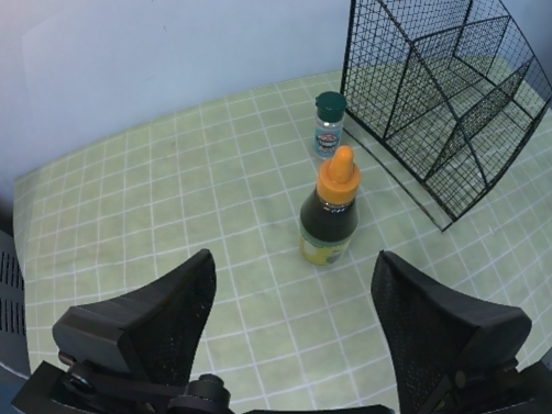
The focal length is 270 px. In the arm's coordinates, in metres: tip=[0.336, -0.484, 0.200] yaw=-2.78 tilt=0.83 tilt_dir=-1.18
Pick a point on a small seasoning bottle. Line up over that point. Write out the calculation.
Small seasoning bottle: pixel (323, 146)
Going straight down, the gripper lands at: (294, 310)
Offset right in the image ~ 0.037 m
Offset up in the image ~ 0.201 m
Image right, in the arm's axes = (cos(yaw), sin(yaw)) = (cos(-2.78), sin(-2.78)) = (-0.935, -0.354)
Image up, in the arm's axes = (-sin(yaw), cos(yaw)) = (0.354, -0.935)
Move = offset right * image right + offset up * image up = 0.037 * (-0.935, -0.354) + 0.201 * (0.354, -0.935) = (0.037, -0.201) m
Target = tip + move = (0.336, -0.484) + (0.037, -0.201) = (0.373, -0.685) m
Distance to move = sqrt(0.037**2 + (-0.201)**2) = 0.204 m
Already lined up (within 0.02 m)? 0.204 >= 0.02, so no
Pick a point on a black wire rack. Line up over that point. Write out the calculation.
Black wire rack: pixel (349, 113)
Going straight down, the gripper lands at: (294, 310)
Offset right in the image ~ 0.076 m
Offset up in the image ~ 0.252 m
Image right, in the arm's axes = (cos(yaw), sin(yaw)) = (cos(-2.78), sin(-2.78)) = (-0.935, -0.354)
Image up, in the arm's axes = (-sin(yaw), cos(yaw)) = (0.354, -0.935)
Move = offset right * image right + offset up * image up = 0.076 * (-0.935, -0.354) + 0.252 * (0.354, -0.935) = (0.018, -0.263) m
Target = tip + move = (0.336, -0.484) + (0.018, -0.263) = (0.354, -0.747) m
Distance to move = sqrt(0.018**2 + (-0.263)**2) = 0.264 m
Already lined up (within 0.02 m)? 0.264 >= 0.02, so no
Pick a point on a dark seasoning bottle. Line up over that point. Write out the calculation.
Dark seasoning bottle: pixel (331, 241)
Going straight down, the gripper lands at: (294, 310)
Offset right in the image ~ 0.031 m
Offset up in the image ~ 0.051 m
Image right, in the arm's axes = (cos(yaw), sin(yaw)) = (cos(-2.78), sin(-2.78)) = (-0.935, -0.354)
Image up, in the arm's axes = (-sin(yaw), cos(yaw)) = (0.354, -0.935)
Move = offset right * image right + offset up * image up = 0.031 * (-0.935, -0.354) + 0.051 * (0.354, -0.935) = (-0.011, -0.059) m
Target = tip + move = (0.336, -0.484) + (-0.011, -0.059) = (0.325, -0.543) m
Distance to move = sqrt((-0.011)**2 + (-0.059)**2) = 0.060 m
Already lined up (within 0.02 m)? 0.060 >= 0.02, so no
